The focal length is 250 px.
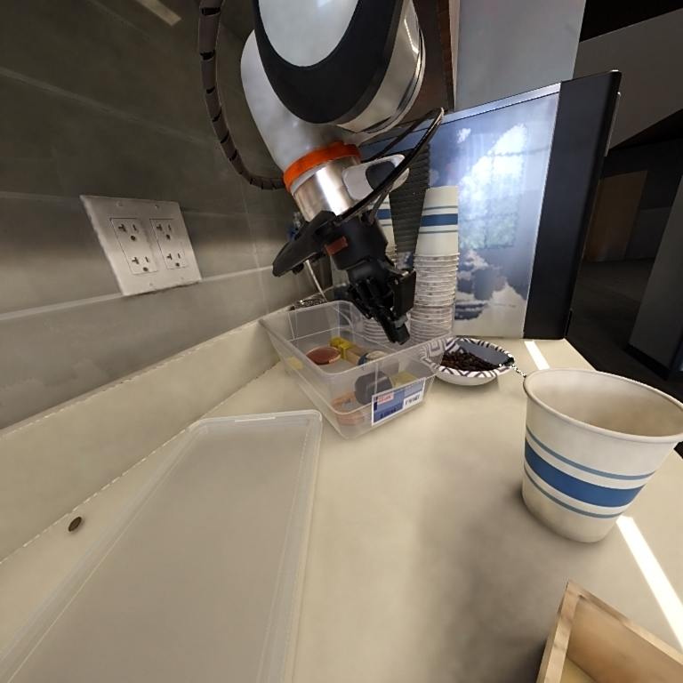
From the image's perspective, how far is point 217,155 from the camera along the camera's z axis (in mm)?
434

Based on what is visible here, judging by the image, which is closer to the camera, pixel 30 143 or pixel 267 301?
pixel 30 143

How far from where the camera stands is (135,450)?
1.077 ft

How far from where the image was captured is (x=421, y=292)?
1.699ft

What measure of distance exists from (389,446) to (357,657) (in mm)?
176

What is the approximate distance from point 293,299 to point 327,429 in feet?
1.305

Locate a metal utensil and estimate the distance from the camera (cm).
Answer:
(481, 351), 43.1 cm

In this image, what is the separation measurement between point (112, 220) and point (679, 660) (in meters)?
0.538

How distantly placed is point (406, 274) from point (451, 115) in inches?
16.24

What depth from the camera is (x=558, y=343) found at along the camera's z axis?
524 mm

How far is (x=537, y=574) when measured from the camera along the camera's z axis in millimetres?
185

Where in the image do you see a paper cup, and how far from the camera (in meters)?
(579, 467), 0.173 meters

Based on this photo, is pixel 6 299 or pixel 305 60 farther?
pixel 6 299

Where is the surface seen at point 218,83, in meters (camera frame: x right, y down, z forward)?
(-0.209, -0.437, 0.429)

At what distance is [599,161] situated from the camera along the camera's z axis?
1.397 ft

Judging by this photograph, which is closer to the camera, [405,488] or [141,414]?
[405,488]

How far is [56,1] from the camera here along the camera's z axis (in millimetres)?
258

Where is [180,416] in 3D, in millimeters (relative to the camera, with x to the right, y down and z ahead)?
(-242, 113, 380)

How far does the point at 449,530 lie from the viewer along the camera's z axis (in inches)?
8.59
